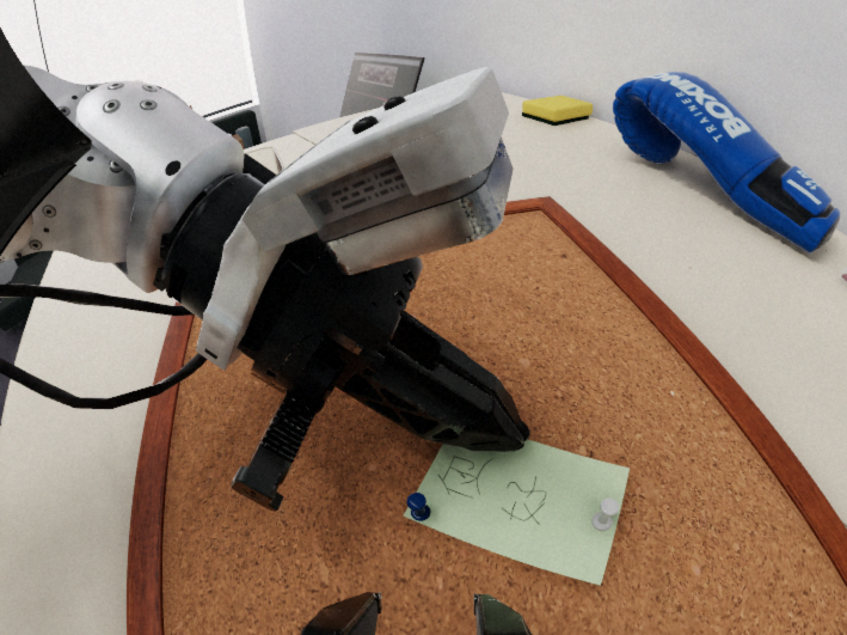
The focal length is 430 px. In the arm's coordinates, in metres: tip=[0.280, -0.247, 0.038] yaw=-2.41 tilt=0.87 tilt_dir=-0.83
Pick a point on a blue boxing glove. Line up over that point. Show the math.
Blue boxing glove: pixel (753, 175)
Going straight down, the gripper lands at: (438, 626)
Offset right in the image ~ 0.294 m
Offset up in the image ~ 0.323 m
Image right, in the arm's axes = (cos(yaw), sin(yaw)) = (cos(-2.41), sin(-2.41)) = (-0.744, -0.668)
Image up, in the arm's axes = (-sin(yaw), cos(yaw)) = (0.668, -0.744)
Move = offset right * image right + offset up * image up = 0.294 * (-0.744, -0.668) + 0.323 * (0.668, -0.744) = (-0.003, -0.437) m
Goal = tip + move = (0.280, -0.247) + (-0.003, -0.437) = (0.277, -0.684) m
Length of the move = sqrt((-0.003)**2 + (-0.437)**2) = 0.437 m
Already lined up (within 0.02 m)? 0.437 >= 0.02, so no
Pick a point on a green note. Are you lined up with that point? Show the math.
Green note: pixel (526, 517)
Going straight down, the gripper lands at: (438, 626)
Offset right in the image ~ 0.031 m
Offset up in the image ~ 0.041 m
Image right, in the arm's axes = (cos(yaw), sin(yaw)) = (cos(-2.41), sin(-2.41)) = (-0.744, -0.668)
Image up, in the arm's axes = (-sin(yaw), cos(yaw)) = (0.668, -0.744)
Move = offset right * image right + offset up * image up = 0.031 * (-0.744, -0.668) + 0.041 * (0.668, -0.744) = (0.004, -0.051) m
Goal = tip + move = (0.280, -0.247) + (0.004, -0.051) = (0.284, -0.298) m
Length of the move = sqrt(0.004**2 + (-0.051)**2) = 0.051 m
Lined up (within 0.02 m)? 0.051 >= 0.02, so no
